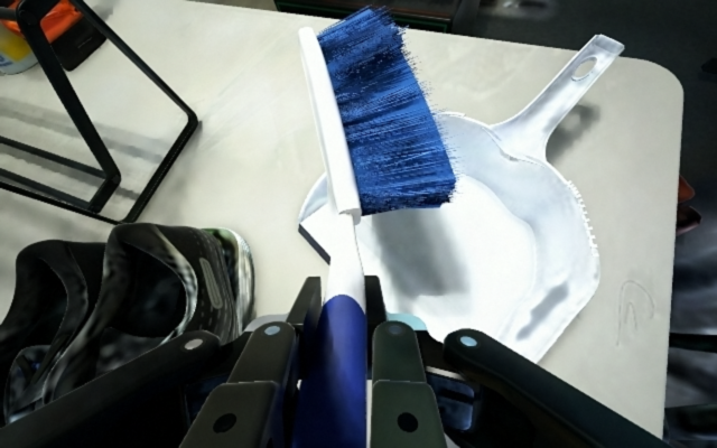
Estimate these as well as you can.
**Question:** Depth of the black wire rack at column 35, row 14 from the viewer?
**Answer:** 0.218 m.

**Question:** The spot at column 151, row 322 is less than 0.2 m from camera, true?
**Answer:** No.

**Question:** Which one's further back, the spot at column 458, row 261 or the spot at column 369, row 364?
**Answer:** The spot at column 458, row 261.

